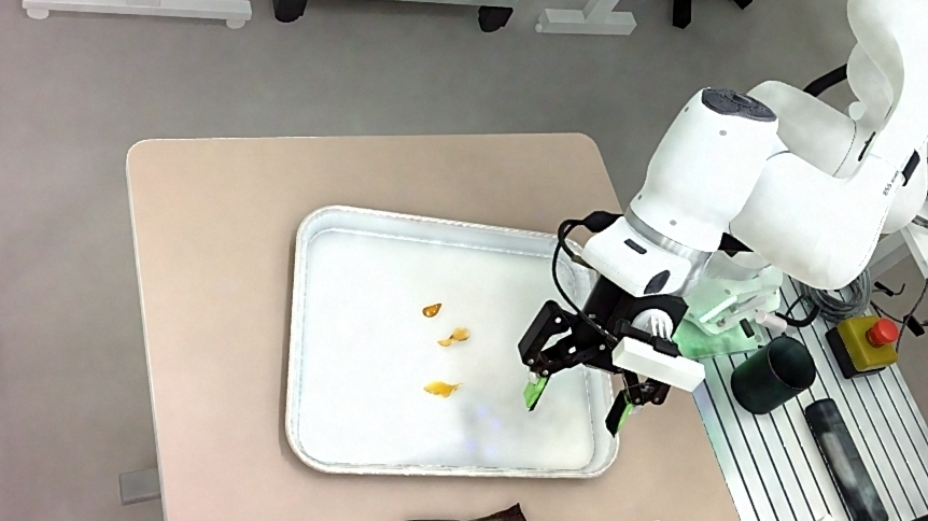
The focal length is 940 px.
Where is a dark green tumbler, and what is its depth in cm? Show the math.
Location: (757, 377)
Endpoints: (736, 399), (809, 351)
Span in the image = √((809 - 736)² + (399 - 351)²) = 87 px
Real span ≈ 12.4 cm
Depth = focal length × real span / span in the image = 940 × 12.4 / 87 = 134.0 cm
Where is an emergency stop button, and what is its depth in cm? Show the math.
Location: (870, 348)
Endpoints: (835, 358), (897, 330)
Span in the image = √((897 - 835)² + (358 - 330)²) = 68 px
Real span ≈ 10.5 cm
Depth = focal length × real span / span in the image = 940 × 10.5 / 68 = 145.1 cm
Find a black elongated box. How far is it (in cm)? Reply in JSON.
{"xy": [853, 480], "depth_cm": 131.3}
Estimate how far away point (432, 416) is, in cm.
99.3
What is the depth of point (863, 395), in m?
1.456
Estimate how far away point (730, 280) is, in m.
1.307
